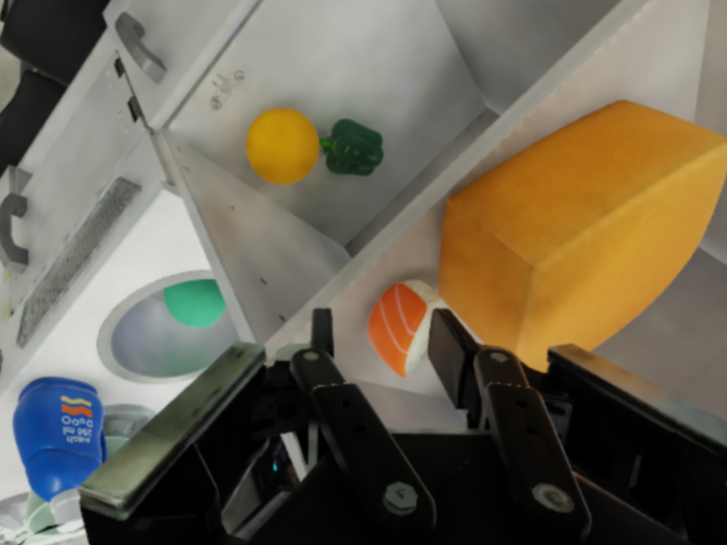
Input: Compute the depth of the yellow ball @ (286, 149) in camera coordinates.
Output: Roughly 35.0 centimetres
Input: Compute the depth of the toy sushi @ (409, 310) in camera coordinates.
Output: Roughly 20.1 centimetres
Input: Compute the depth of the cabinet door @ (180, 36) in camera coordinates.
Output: Roughly 36.6 centimetres
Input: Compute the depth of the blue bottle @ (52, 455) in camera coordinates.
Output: Roughly 33.4 centimetres
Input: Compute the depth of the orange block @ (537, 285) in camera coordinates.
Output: Roughly 16.0 centimetres
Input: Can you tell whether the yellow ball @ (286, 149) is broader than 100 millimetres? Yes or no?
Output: No
